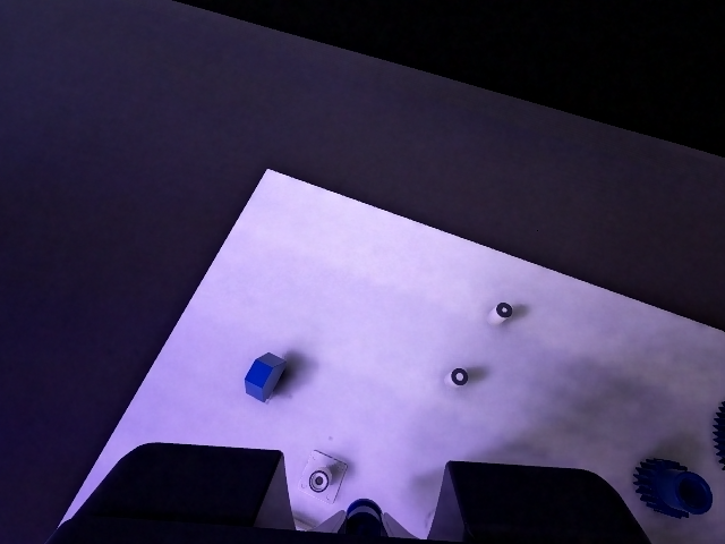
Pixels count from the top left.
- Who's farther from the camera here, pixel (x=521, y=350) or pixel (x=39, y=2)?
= pixel (x=39, y=2)
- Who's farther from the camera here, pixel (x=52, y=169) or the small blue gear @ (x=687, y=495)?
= pixel (x=52, y=169)
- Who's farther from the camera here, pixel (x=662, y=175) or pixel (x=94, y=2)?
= pixel (x=94, y=2)
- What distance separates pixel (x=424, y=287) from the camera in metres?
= 0.216
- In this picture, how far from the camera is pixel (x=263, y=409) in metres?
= 0.195
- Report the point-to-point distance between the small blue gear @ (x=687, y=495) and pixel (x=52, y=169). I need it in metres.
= 0.380
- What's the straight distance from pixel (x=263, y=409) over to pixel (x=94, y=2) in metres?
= 0.334
